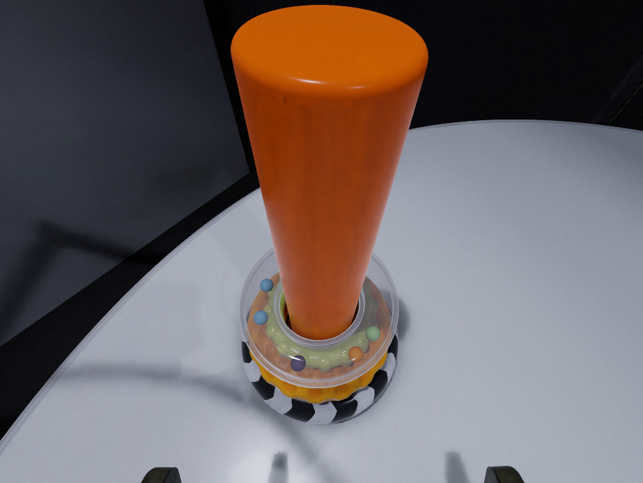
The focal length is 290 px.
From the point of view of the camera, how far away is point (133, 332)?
0.727 ft

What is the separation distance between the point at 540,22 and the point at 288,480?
101.3 cm

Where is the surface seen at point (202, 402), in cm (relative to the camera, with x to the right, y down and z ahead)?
(-7.7, 10.4, 19.2)

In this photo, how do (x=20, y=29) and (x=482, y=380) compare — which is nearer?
(x=482, y=380)

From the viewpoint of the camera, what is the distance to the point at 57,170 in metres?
1.152

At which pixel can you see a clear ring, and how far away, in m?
(259,337), 0.136 m

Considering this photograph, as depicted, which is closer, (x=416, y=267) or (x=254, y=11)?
(x=416, y=267)

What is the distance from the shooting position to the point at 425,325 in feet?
0.715

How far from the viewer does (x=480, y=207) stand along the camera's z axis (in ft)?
0.942

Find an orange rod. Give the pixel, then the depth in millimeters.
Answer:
(318, 128), 53 millimeters

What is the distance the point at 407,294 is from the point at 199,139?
161.2 centimetres

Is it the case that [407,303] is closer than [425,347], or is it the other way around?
[425,347]

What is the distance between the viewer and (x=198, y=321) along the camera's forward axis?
225 millimetres

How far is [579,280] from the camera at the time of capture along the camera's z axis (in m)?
0.236

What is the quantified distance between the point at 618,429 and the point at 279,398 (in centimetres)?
20.9

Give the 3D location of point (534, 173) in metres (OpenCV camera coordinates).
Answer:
(0.237, -0.075, 0.315)

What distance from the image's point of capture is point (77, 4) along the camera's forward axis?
0.969 metres

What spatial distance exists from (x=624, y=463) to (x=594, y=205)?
0.746 ft

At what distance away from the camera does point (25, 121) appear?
101.5 centimetres
